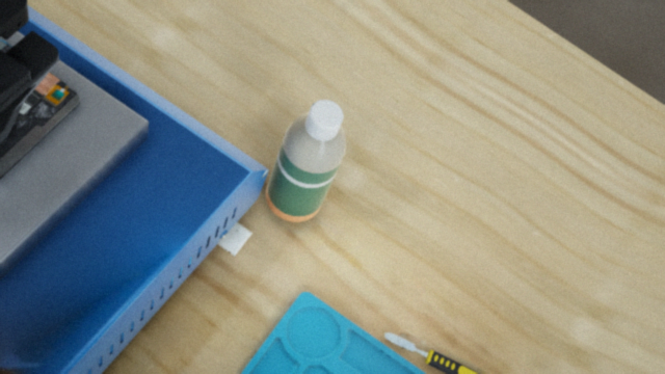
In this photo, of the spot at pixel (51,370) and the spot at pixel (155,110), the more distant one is the spot at pixel (155,110).
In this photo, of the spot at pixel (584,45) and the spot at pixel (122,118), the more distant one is the spot at pixel (584,45).
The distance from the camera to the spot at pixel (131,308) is 0.558m.
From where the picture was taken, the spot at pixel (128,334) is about 0.600m away.
